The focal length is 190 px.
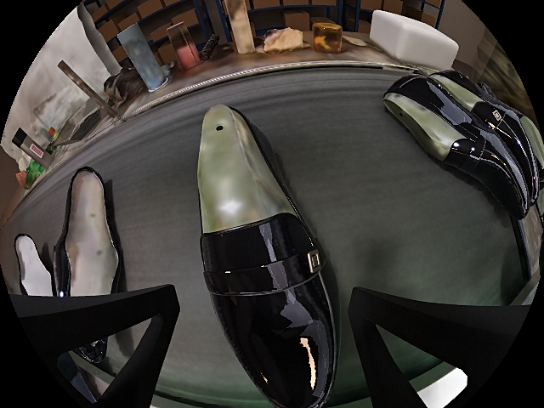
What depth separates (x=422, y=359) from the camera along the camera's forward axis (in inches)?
4.09

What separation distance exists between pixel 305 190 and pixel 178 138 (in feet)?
0.675

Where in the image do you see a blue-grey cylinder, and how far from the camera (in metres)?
[149, 67], 0.282 metres

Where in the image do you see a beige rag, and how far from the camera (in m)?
(292,41), 0.307 m

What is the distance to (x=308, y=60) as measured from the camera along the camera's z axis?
298mm

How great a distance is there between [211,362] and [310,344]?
11.1 cm

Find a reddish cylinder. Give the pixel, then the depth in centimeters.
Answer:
(178, 30), 26.2 centimeters

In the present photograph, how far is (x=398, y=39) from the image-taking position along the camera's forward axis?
23.8cm

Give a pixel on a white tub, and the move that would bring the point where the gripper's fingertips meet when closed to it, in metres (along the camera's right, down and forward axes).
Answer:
(404, 42), offset (0.285, -0.385, 0.162)

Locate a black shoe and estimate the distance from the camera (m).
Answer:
(266, 281), 0.098 m

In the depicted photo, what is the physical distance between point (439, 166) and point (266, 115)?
0.252 meters

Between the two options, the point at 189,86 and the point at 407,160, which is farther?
the point at 189,86

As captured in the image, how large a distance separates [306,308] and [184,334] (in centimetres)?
13.5

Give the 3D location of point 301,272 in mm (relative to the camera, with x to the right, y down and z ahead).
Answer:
(17, 40, 106)

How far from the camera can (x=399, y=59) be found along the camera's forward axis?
27.4 cm

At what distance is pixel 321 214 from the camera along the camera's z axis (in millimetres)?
182

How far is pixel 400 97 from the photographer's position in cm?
19.0

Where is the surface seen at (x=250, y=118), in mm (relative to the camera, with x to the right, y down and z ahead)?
(-30, -119, 249)

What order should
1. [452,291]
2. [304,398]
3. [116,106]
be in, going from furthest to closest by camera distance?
[116,106], [452,291], [304,398]

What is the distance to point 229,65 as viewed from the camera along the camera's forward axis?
326mm

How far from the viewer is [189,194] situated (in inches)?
8.28

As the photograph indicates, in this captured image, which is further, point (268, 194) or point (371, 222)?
point (371, 222)
